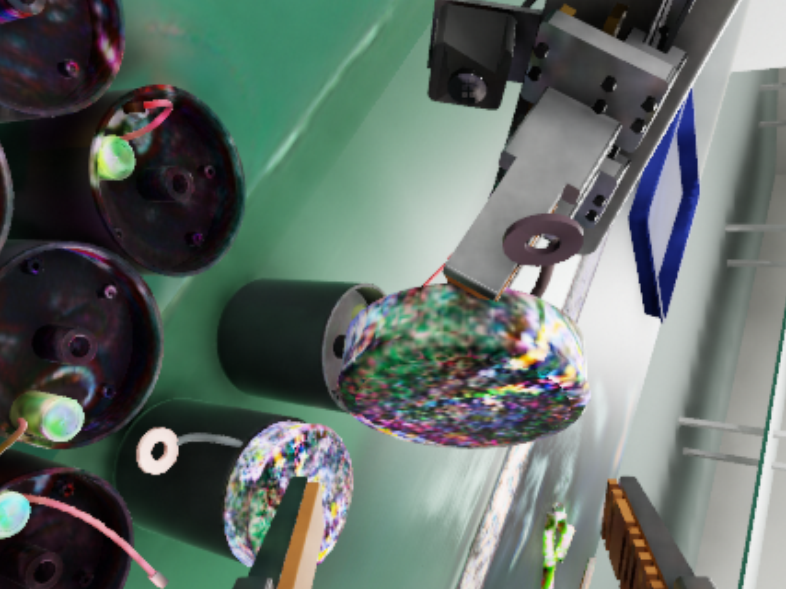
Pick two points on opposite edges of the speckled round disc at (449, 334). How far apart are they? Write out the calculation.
True size ≈ 6.6 cm
Edge pixels: (344, 339), (579, 328)
Apparent size = √((579 - 344)² + (339 - 328)²) = 235 px
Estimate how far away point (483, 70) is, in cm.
20.8
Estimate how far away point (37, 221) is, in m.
0.274
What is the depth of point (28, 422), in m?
0.242
